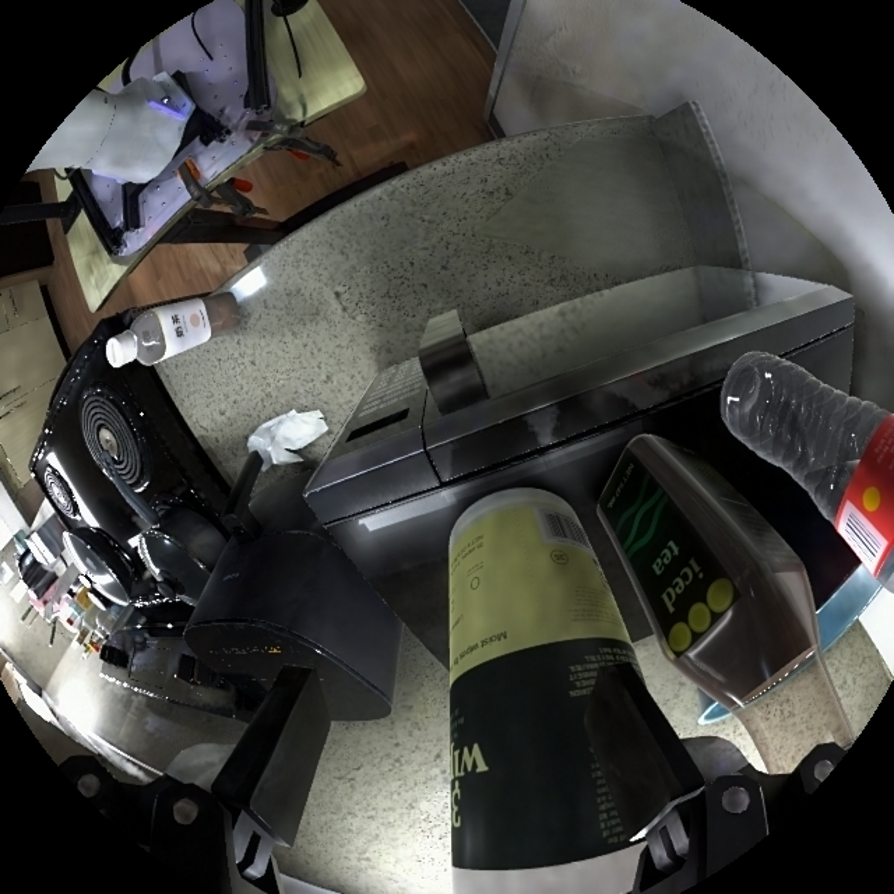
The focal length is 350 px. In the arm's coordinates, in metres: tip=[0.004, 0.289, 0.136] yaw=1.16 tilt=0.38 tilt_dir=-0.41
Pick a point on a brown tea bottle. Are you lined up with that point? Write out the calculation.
Brown tea bottle: at (671, 551)
Spot straight below the gripper: (450, 428)
Gap right in the picture ≈ 0.096 m
Gap up in the picture ≈ -0.017 m
Picture right, in the arm's axes = (cos(yaw), sin(yaw)) = (cos(1.16), sin(1.16)) = (0.399, 0.917)
Picture up, in the arm's axes = (-sin(yaw), cos(yaw)) = (-0.917, 0.399)
Move = gap right × picture right + gap up × picture up = 0.096 × (0.399, 0.917) + (-0.017) × (-0.917, 0.399) = (0.054, 0.081) m
New position = tip + move = (0.004, 0.289) + (0.054, 0.081) = (0.058, 0.370) m
Length of the move = √(0.054² + 0.081²) = 0.097 m
Lined up (within 0.02 m)? 0.097 ≥ 0.02, so no
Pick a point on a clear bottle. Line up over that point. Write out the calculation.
Clear bottle: at (791, 412)
Spot straight below the gripper: (450, 428)
Gap right in the picture ≈ 0.169 m
Gap up in the picture ≈ 0.044 m
Picture right, in the arm's axes = (cos(yaw), sin(yaw)) = (cos(1.16), sin(1.16)) = (0.399, 0.917)
Picture up, in the arm's axes = (-sin(yaw), cos(yaw)) = (-0.917, 0.399)
Move = gap right × picture right + gap up × picture up = 0.169 × (0.399, 0.917) + 0.044 × (-0.917, 0.399) = (0.027, 0.173) m
New position = tip + move = (0.004, 0.289) + (0.027, 0.173) = (0.031, 0.462) m
Length of the move = √(0.027² + 0.173²) = 0.175 m
Lined up before the move (within 0.02 m)? 0.175 ≥ 0.02, so no
